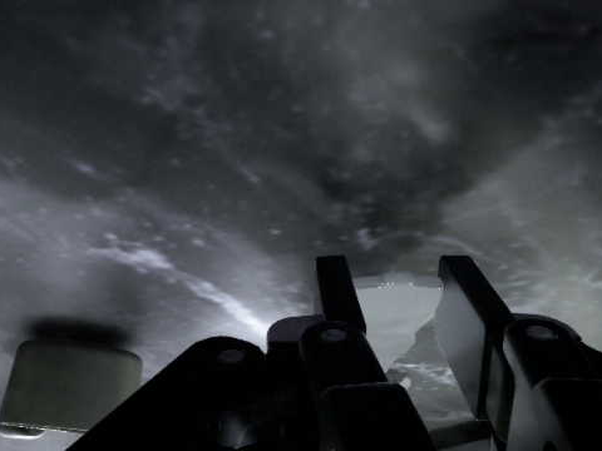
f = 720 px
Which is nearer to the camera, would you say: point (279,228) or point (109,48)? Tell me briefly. Point (109,48), by the look of it.
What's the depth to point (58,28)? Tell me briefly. About 4 inches.
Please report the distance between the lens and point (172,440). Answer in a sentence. It's 4 inches away.
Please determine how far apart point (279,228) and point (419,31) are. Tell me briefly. Approximately 3 inches.
